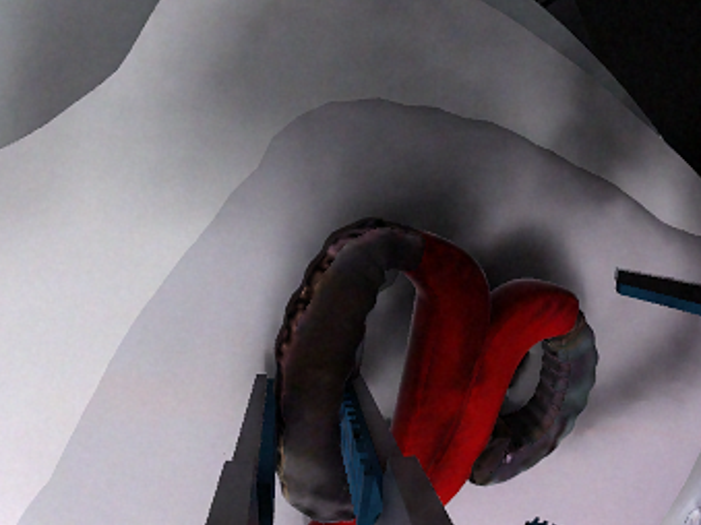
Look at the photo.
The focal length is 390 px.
Prompt: Estimate the distance from the camera to the flat white cloth at column 32, row 253.
Response: Roughly 10.2 cm

Prompt: Depth of pixel column 474, row 13 from the viewer?
Response: Roughly 11.9 cm

Prompt: How far away from the viewer does pixel column 269, row 331 sit?
Response: Roughly 11.7 cm

Prompt: Camera distance of pixel column 470, row 521?
Response: Roughly 14.1 cm

Prompt: what depth is pixel column 590, row 464 at
Response: Roughly 14.7 cm

Prompt: How far does pixel column 89, row 360 lie from the point of view of this shot?
Response: Roughly 11.1 cm

Prompt: What's the length of the vector from the flat white cloth at column 32, row 253 to pixel column 470, row 521?
Response: Roughly 21.0 cm

Prompt: How much distance separates the camera from pixel column 352, row 131?
Response: Roughly 11.3 cm

